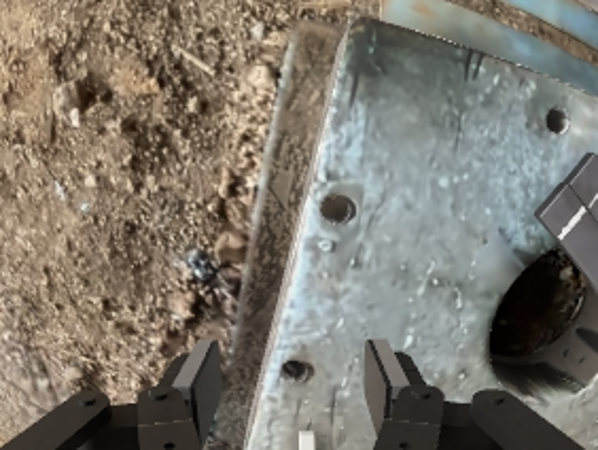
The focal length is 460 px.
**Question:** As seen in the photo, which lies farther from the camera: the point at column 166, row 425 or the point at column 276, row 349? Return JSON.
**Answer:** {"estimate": "point at column 276, row 349"}

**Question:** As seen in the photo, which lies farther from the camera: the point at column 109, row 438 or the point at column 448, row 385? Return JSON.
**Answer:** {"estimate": "point at column 448, row 385"}

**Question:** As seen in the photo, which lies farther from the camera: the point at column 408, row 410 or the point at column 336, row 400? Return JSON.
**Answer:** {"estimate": "point at column 336, row 400"}

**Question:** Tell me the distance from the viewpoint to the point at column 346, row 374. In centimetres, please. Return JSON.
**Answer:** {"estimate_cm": 25.4}

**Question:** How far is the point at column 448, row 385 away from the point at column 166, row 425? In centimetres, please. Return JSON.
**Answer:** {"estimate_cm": 21.2}

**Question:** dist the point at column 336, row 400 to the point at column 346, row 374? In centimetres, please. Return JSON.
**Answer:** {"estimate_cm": 1.9}

